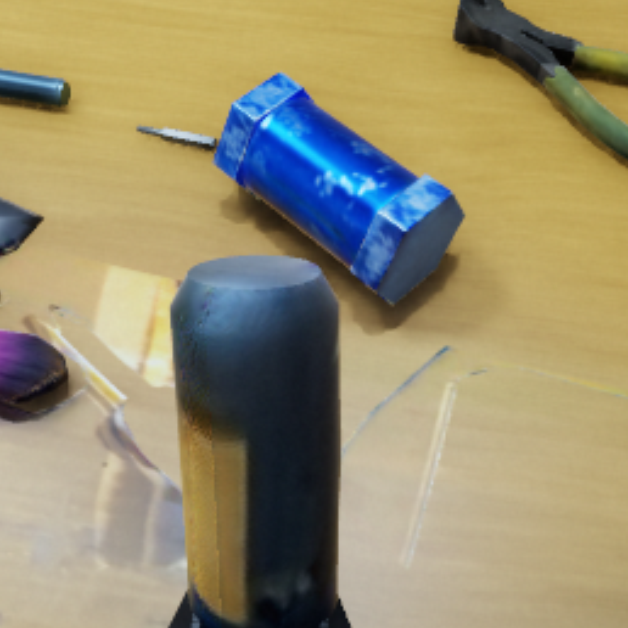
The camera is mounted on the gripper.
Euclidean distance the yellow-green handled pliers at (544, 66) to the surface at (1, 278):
19.1 cm.
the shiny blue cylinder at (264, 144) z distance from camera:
25.2 cm.
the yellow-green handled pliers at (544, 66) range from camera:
30.2 cm.
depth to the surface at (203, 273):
10.3 cm.
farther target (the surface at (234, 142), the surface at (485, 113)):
The surface at (485, 113).
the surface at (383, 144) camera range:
29.3 cm.
